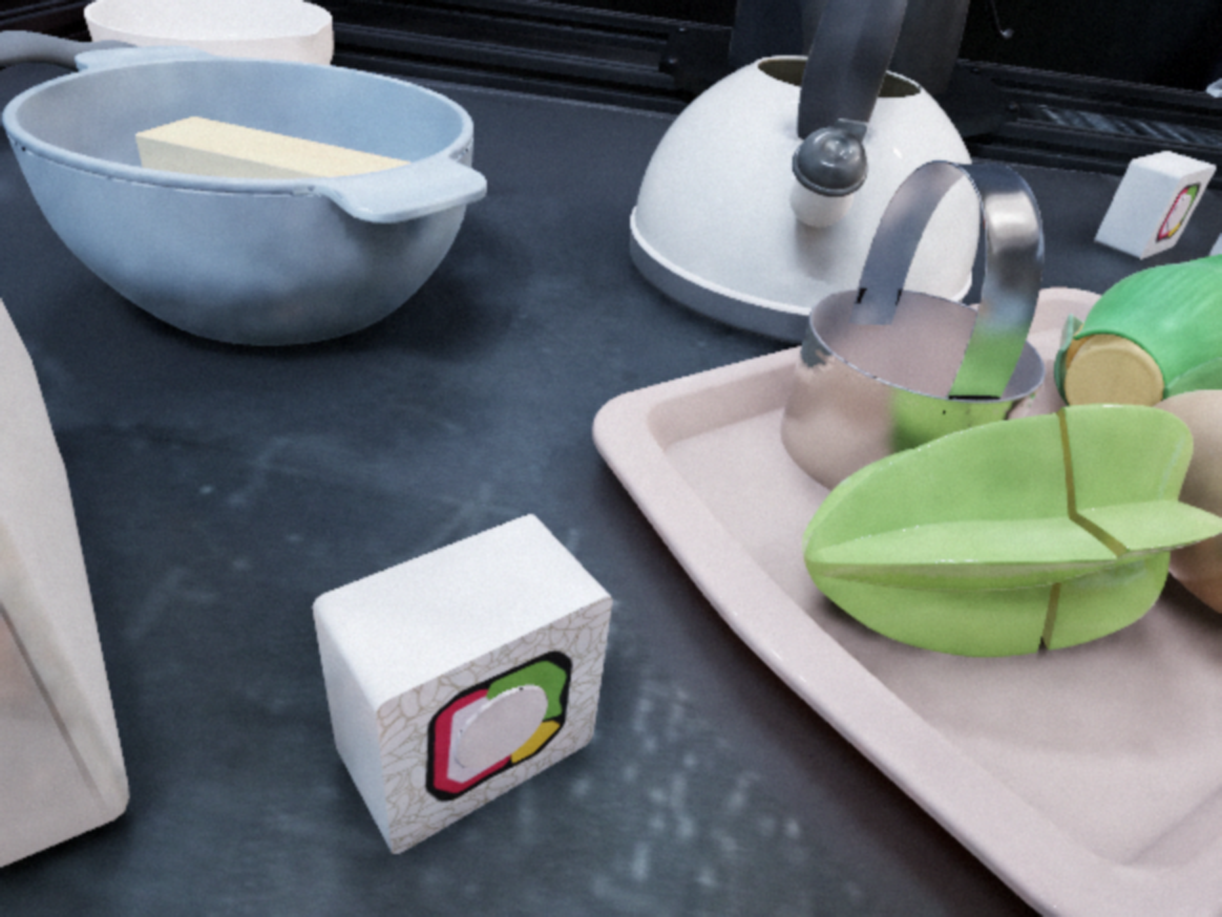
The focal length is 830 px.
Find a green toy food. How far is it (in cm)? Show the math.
Location: (1074, 491)
Endpoints: (813, 583), (1177, 502)
Span in the image = √((1177 − 813)² + (583 − 502)²) = 373 px
Actual span ≈ 6.9 cm
Distance from the camera = focal length × actual span ÷ span in the image = 830 × 6.9 ÷ 373 = 15.4 cm
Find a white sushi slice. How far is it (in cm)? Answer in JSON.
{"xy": [428, 707], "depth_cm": 10.9}
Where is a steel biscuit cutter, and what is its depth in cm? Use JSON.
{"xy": [913, 356], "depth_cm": 23.0}
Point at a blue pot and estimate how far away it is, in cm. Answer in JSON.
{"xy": [249, 247], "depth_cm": 19.6}
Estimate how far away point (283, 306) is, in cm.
21.2
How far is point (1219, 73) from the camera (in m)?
0.620
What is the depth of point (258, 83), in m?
0.277
